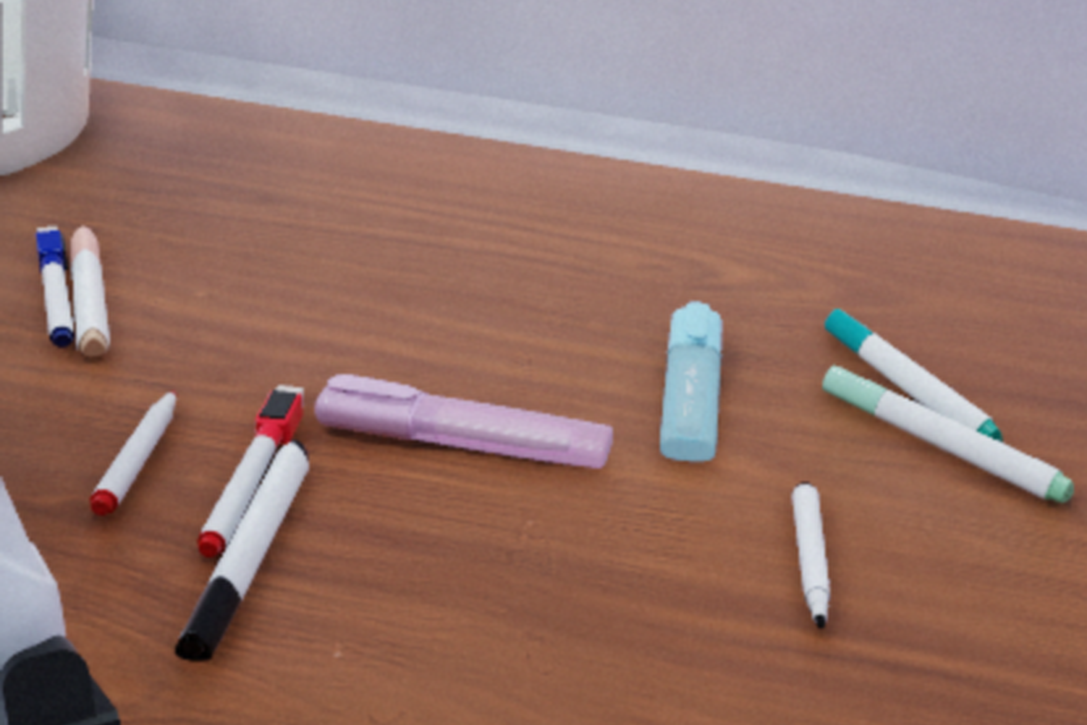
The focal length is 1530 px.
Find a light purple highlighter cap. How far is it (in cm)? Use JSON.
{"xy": [349, 393], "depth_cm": 61.7}
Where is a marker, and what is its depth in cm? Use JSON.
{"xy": [1014, 464], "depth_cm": 62.4}
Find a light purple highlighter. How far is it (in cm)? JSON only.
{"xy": [569, 446], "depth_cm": 60.5}
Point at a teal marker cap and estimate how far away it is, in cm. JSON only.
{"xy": [839, 318], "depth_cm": 73.5}
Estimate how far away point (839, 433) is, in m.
0.655
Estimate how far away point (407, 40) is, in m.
0.992
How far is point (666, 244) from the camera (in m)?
0.825
